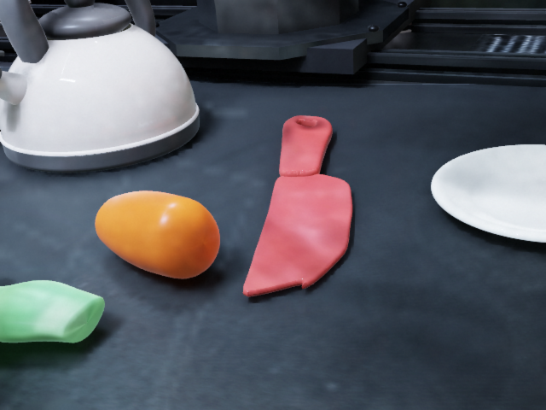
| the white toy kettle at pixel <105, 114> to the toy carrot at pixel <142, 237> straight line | 0.139 meters |
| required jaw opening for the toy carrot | 0.032 meters |
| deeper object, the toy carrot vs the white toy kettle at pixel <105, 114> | the white toy kettle |
